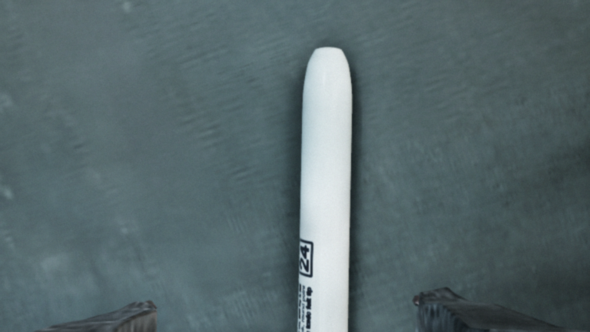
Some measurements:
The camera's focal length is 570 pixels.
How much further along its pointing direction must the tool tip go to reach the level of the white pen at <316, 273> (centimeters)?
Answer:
Something like 2.5 centimeters.
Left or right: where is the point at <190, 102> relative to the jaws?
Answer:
left
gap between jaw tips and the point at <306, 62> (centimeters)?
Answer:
Around 6.1 centimeters to the point at <306, 62>.
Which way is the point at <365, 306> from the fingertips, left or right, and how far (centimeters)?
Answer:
Roughly 1.8 centimeters right.
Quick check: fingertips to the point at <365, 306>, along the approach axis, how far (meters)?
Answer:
Something like 0.033 meters.
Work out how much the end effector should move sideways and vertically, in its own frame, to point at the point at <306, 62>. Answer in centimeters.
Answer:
The gripper should go 0.4 centimeters right and 3.7 centimeters up.
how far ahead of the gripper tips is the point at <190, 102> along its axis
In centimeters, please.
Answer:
Around 4.6 centimeters forward.
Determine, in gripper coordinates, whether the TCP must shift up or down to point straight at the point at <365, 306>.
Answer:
Move down.
